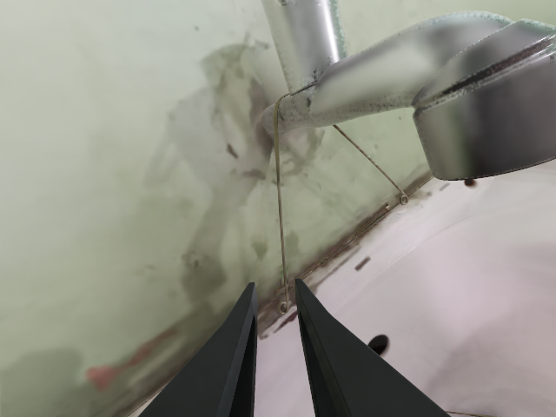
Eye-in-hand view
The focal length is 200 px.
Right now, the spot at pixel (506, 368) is 21.9 cm from the gripper tips.
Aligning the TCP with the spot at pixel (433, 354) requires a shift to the right.
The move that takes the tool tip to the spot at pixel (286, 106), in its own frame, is 0.6 cm right, 8.7 cm up and 2.3 cm forward.
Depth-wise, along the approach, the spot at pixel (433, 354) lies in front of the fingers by 2.1 cm.
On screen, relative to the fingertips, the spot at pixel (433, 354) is lower.
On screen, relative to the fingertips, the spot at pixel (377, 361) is lower.
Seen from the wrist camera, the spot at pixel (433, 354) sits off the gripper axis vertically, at 10.7 cm down.
